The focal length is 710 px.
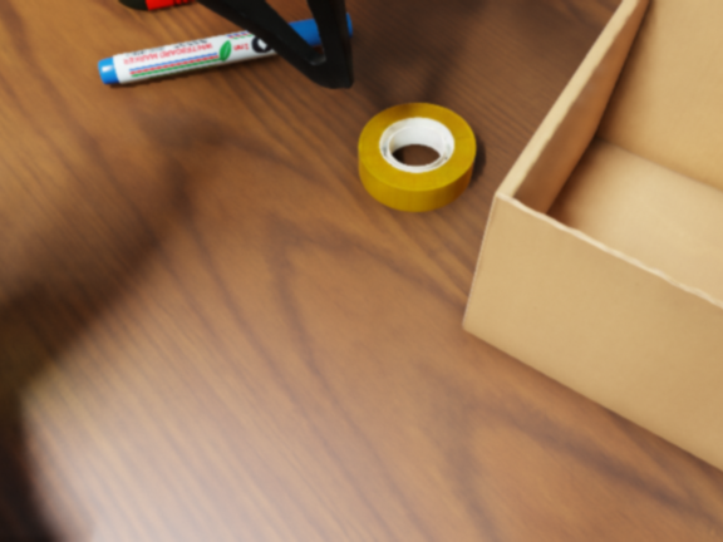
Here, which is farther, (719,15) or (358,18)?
(358,18)

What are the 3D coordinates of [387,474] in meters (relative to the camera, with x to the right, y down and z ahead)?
(0.010, 0.080, 0.281)

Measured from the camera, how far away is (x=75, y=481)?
279 mm

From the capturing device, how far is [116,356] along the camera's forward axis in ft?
1.006

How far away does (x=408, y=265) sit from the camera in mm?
330

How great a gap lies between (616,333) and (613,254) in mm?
43

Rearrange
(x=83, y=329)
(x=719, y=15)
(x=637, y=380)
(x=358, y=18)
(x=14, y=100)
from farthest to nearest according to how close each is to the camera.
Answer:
1. (x=358, y=18)
2. (x=14, y=100)
3. (x=83, y=329)
4. (x=719, y=15)
5. (x=637, y=380)

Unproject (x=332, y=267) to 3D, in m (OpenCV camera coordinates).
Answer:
(-0.014, -0.001, 0.329)

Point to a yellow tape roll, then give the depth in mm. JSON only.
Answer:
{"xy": [403, 129], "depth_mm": 350}

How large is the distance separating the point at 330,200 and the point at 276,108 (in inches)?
2.67

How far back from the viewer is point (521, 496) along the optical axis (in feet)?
0.908

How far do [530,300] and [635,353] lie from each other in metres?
0.039

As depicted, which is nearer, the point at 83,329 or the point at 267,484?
the point at 267,484

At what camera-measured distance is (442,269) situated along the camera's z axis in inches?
12.93

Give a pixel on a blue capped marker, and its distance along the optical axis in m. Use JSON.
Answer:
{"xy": [171, 54], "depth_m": 0.380}

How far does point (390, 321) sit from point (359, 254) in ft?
0.124

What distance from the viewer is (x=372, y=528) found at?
0.270 m

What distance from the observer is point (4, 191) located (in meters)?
0.353

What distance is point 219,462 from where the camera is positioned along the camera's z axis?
283 mm
